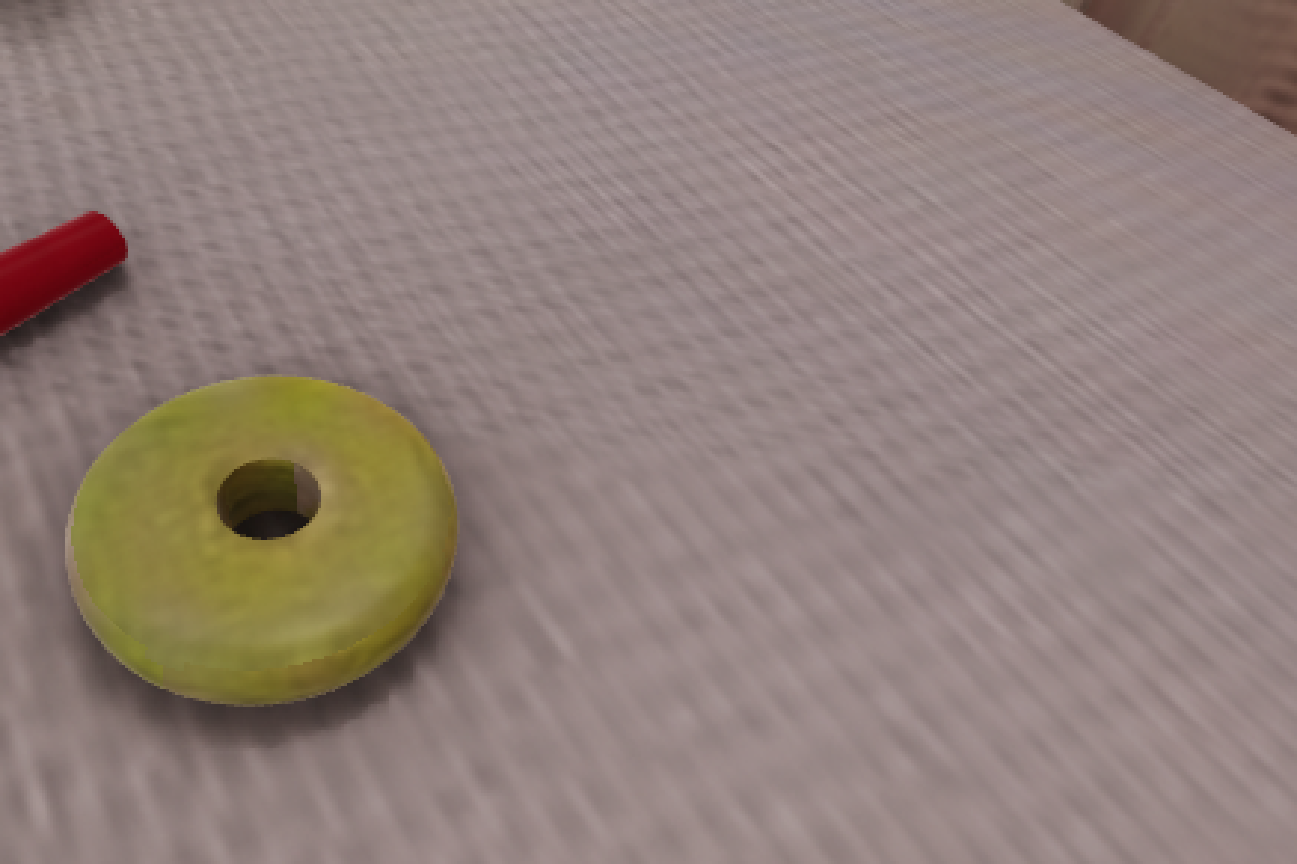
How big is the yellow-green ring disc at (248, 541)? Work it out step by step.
Physical size ≈ 6.5 cm
Opposite edges: (66, 541), (457, 541)
Size in pixels = 457 - 66 = 391 px
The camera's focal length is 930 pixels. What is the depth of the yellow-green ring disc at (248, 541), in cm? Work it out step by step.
Distance from the camera = focal length × physical size / size in pixels = 930 × 6.5 / 391 = 15.5 cm
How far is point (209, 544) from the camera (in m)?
0.16
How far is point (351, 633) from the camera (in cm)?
15.2
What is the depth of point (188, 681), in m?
0.15
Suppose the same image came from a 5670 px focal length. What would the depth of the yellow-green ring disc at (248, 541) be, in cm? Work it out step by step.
Distance from the camera = focal length × physical size / size in pixels = 5670 × 6.5 / 391 = 94.3 cm
